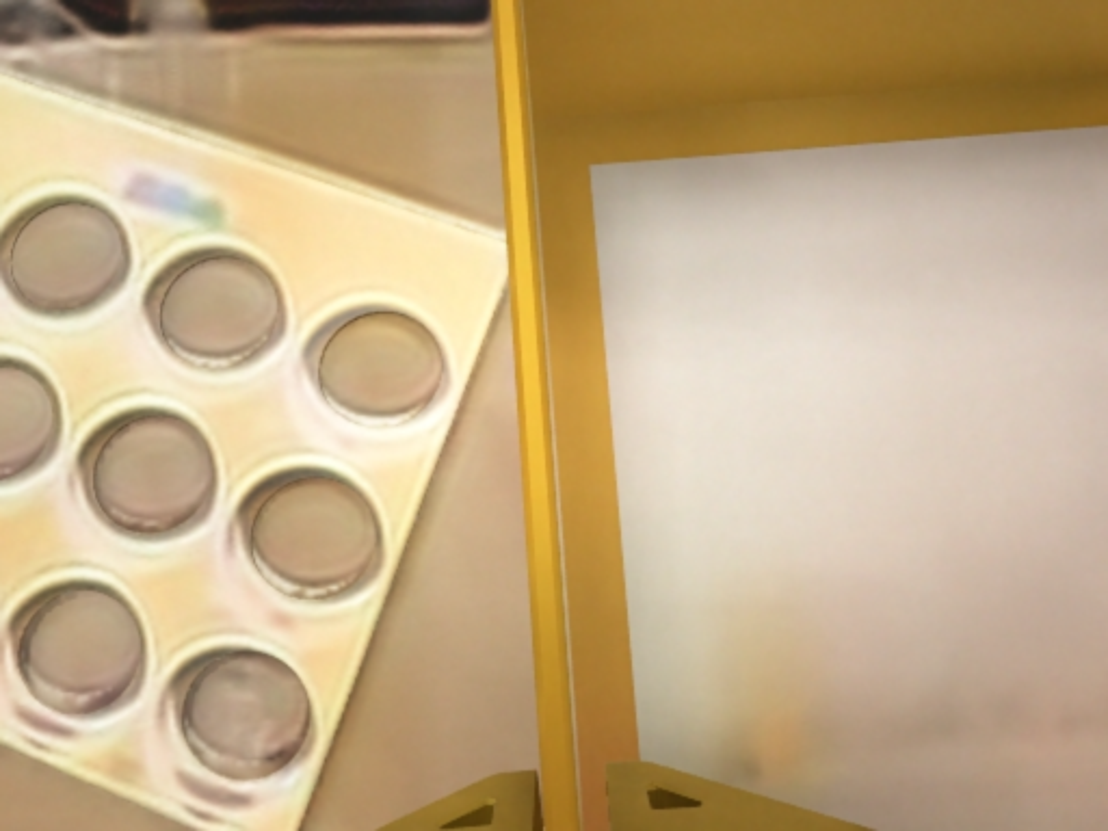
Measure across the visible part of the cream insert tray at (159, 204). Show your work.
Physical size: about 19.1 cm
Opposite edges: (56, 769), (259, 160)
Apparent size = sqrt((259 - 56)^2 + (769 - 160)^2) = 642 px
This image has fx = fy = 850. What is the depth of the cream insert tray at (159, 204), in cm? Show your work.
Distance from the camera = focal length * physical size / apparent size = 850 * 19.1 / 642 = 25.3 cm
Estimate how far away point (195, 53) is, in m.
0.278
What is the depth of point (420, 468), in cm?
25.0
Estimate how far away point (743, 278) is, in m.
0.124
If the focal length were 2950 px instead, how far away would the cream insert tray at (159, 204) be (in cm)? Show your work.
Distance from the camera = focal length * physical size / apparent size = 2950 * 19.1 / 642 = 87.8 cm
